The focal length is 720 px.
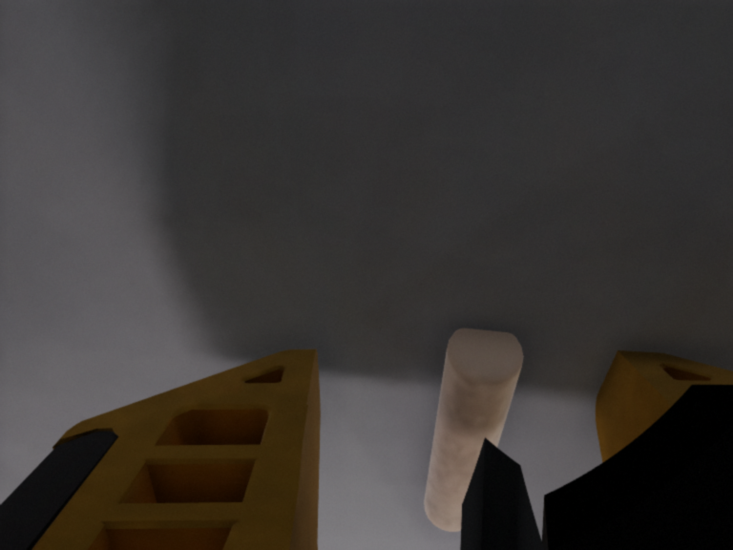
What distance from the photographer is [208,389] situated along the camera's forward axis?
0.087 metres

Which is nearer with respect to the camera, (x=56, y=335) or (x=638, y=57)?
(x=638, y=57)

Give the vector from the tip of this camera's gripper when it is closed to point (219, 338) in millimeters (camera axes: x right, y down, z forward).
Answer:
(-37, -4, 6)

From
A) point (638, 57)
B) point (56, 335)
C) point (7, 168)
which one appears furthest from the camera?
point (56, 335)

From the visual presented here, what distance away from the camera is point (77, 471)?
0.068 m

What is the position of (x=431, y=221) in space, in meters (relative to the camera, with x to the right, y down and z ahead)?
(0.008, -0.006, 0.086)

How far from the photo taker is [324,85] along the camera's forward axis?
73 mm

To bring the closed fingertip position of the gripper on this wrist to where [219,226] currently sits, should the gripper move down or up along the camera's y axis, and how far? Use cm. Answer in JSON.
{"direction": "up", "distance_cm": 2.0}

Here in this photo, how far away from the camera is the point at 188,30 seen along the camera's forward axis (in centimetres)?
7.0

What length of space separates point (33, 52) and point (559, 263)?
6.4cm

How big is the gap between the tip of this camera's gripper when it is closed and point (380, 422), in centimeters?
2.6

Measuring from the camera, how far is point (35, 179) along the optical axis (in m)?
0.090

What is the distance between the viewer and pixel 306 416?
80mm

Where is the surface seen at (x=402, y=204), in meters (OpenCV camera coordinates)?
(0.004, -0.008, 0.085)

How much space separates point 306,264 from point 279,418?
2.4cm

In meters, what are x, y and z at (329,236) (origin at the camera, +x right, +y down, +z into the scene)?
(-0.005, -0.005, 0.091)

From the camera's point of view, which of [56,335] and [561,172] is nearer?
[561,172]

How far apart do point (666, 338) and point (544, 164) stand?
3.5 cm

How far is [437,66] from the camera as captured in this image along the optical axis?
0.070 meters

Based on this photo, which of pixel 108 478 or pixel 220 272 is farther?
pixel 220 272

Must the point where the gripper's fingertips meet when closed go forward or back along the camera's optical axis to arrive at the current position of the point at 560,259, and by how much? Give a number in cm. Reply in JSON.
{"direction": "back", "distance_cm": 1.9}

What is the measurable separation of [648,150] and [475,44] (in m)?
0.022

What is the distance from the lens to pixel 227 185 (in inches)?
3.40

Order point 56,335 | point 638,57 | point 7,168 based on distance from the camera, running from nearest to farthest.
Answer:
1. point 638,57
2. point 7,168
3. point 56,335

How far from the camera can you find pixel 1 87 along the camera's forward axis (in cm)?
7.9

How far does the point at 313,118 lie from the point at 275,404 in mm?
32

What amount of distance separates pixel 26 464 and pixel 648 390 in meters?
0.139
